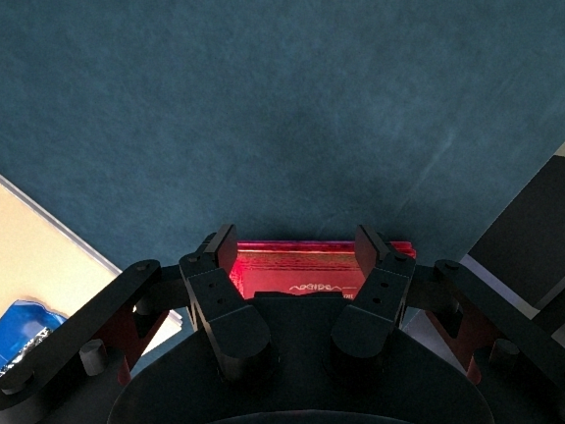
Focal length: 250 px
Which one's further back, the spot at (5, 350) or the spot at (88, 379)?
(A) the spot at (88, 379)
(B) the spot at (5, 350)
Answer:
(B) the spot at (5, 350)
which one is more distant the spot at (273, 337) or the spot at (293, 220)
(A) the spot at (293, 220)
(B) the spot at (273, 337)
Answer:
(A) the spot at (293, 220)
In this image, which is closer: the spot at (410, 233) or the spot at (319, 334)?
(A) the spot at (319, 334)
(B) the spot at (410, 233)
Answer:
(A) the spot at (319, 334)
camera to the spot at (415, 199) distance pls
(A) 12 cm
(B) 19 cm
(C) 5 cm
(D) 7 cm
Answer:
(B) 19 cm
Now find how far the spot at (88, 379) is from the spot at (319, 334).
(A) 6 cm
(B) 24 cm
(C) 12 cm
Answer:
(A) 6 cm
